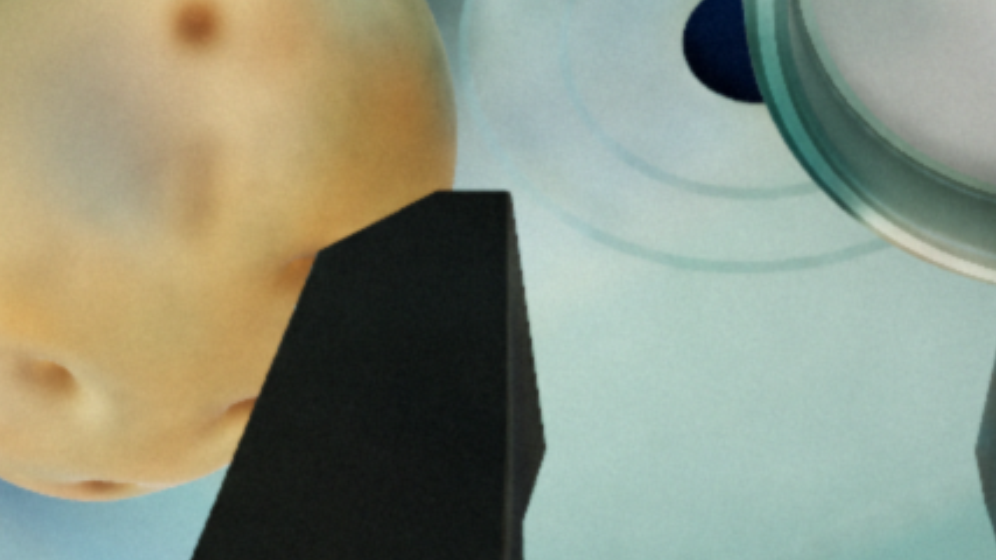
### The spot at x=204, y=236: how far in front of the fingers, along the direction the hand points?
a. 0.6 cm
b. 4.3 cm
c. 2.3 cm
d. 1.2 cm
b. 4.3 cm

### Looking at this frame, how far are the fingertips from the potato?
a. 7.1 cm
b. 14.4 cm
a. 7.1 cm

### What lateral offset do the fingertips have to make up to be aligned with the spot at x=204, y=236?
a. 4.7 cm left
b. 4.7 cm right
a. 4.7 cm left

